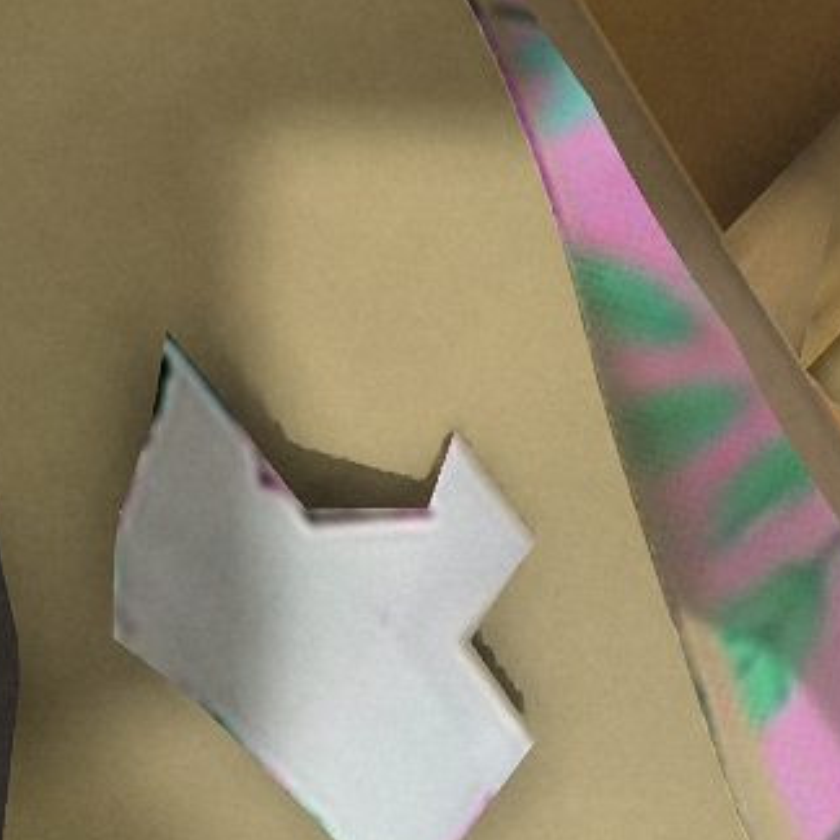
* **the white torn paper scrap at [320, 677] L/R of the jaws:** left
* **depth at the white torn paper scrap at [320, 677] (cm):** 24.1
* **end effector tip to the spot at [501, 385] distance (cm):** 13.9
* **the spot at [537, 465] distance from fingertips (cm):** 14.0
